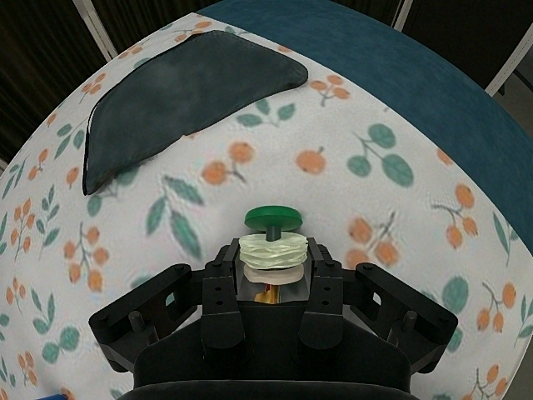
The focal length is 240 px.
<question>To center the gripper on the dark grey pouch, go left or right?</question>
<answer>left</answer>
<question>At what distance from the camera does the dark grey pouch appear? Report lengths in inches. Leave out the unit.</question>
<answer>8.5</answer>
